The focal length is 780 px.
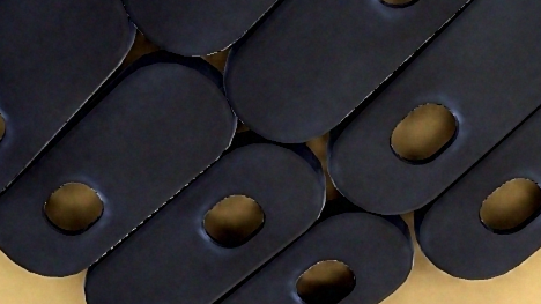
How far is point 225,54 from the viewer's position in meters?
0.118

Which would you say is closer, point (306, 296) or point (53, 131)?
point (53, 131)

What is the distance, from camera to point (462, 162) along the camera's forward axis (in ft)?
0.394

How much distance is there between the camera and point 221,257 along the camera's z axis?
13.0 cm

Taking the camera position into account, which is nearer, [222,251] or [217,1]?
[217,1]

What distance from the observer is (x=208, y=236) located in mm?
128

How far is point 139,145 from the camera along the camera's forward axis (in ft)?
0.395

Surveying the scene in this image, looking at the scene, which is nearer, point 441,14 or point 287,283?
point 441,14

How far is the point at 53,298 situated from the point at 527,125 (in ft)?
0.287

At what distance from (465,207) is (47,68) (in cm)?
6.8

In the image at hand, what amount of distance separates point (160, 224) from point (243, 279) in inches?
0.68

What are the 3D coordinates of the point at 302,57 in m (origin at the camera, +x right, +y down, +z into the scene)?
(0.005, -0.014, 0.112)

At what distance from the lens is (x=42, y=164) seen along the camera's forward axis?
12.3cm

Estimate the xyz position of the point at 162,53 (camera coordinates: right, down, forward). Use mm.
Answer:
(-16, -15, 116)

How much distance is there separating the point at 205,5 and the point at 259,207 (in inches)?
1.50

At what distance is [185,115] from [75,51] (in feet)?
0.061

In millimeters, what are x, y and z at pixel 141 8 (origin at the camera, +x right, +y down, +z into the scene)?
(-18, -20, 110)

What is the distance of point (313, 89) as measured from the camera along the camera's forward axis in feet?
0.377

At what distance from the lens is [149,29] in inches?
4.37

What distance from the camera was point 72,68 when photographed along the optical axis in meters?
0.114
